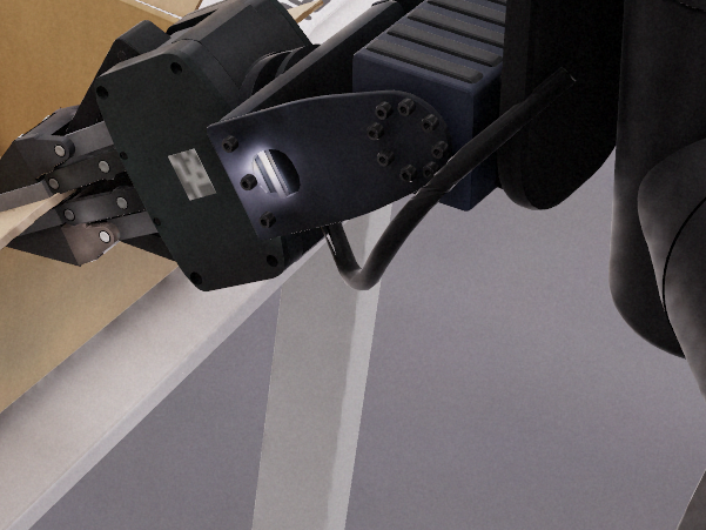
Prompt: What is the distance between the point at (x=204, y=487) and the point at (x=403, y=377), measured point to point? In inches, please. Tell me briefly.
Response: roughly 8.5 inches

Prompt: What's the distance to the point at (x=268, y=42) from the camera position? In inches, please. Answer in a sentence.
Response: That's 38.7 inches.

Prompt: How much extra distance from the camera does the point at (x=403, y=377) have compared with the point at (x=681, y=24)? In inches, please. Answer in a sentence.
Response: It's 65.4 inches farther away.

